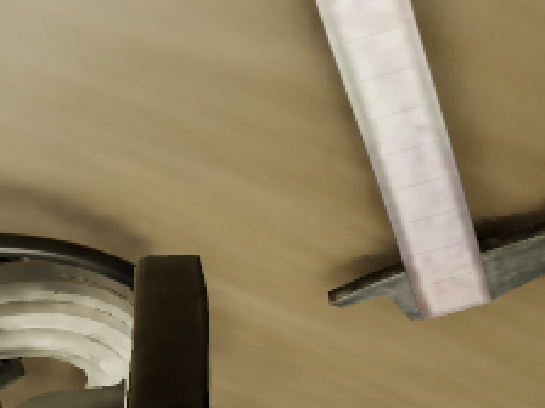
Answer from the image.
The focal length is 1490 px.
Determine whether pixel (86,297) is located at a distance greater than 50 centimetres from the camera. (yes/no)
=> no
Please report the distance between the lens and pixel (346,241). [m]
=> Roughly 0.314 metres.
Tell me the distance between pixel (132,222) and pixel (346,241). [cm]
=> Roughly 4.6 centimetres in a straight line.
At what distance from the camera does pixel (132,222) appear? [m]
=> Looks like 0.302 metres.
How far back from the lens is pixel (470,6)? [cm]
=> Estimated at 27.3 centimetres.
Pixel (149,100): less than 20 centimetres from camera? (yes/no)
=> no
